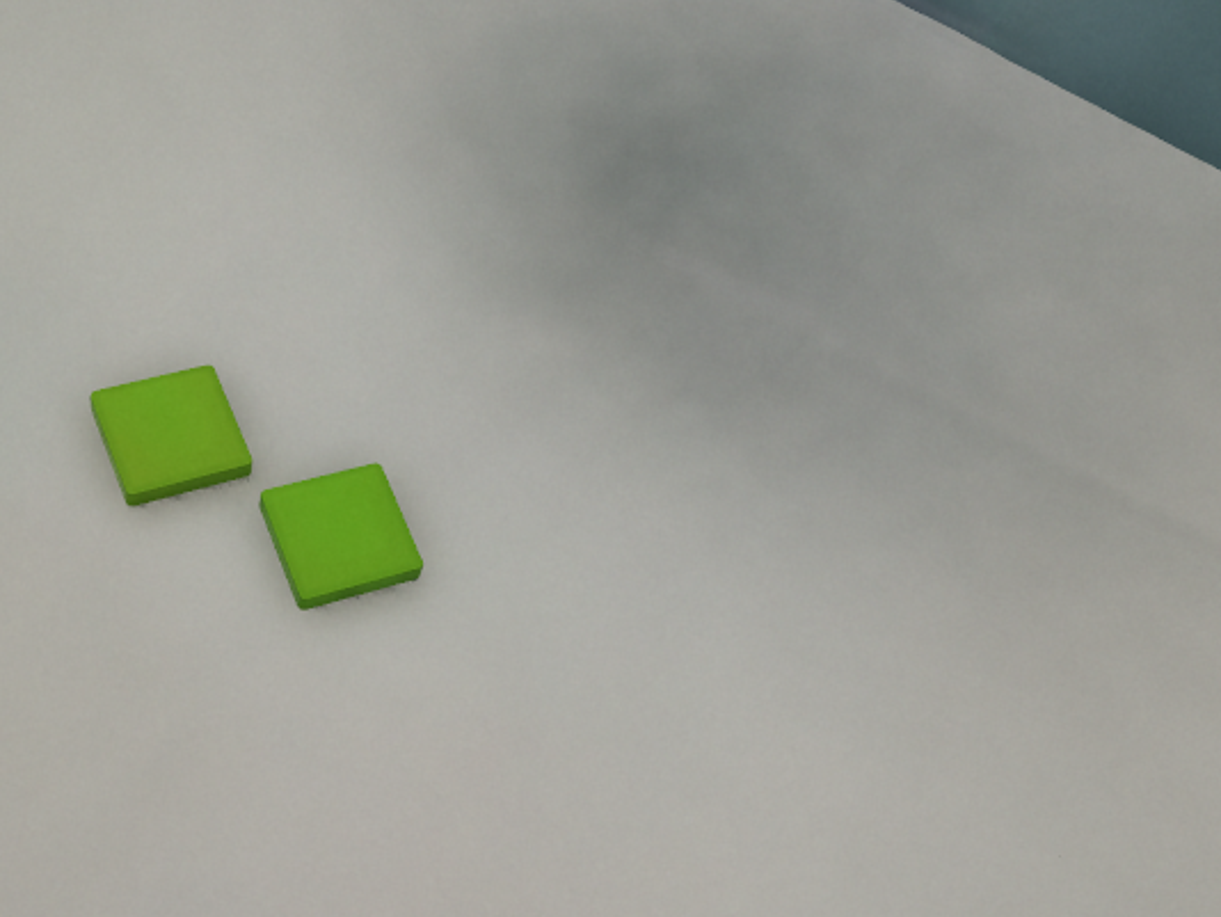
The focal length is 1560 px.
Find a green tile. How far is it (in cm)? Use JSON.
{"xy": [136, 421], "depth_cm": 31.0}
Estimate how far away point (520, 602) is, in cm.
31.3
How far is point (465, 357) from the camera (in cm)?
34.4
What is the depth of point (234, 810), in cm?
27.8
